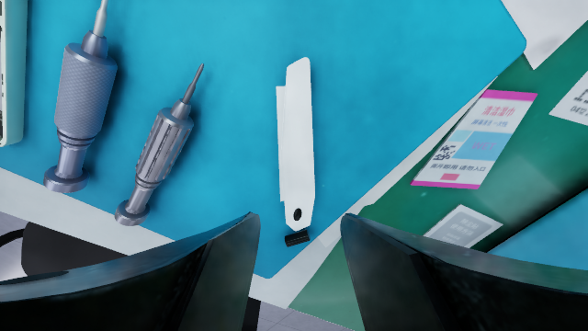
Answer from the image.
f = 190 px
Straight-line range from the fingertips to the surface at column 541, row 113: 14.3 cm.
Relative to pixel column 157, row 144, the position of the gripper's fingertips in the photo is lower.
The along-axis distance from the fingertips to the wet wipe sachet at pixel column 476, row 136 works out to 3.2 cm.
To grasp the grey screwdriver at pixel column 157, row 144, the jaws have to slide left.
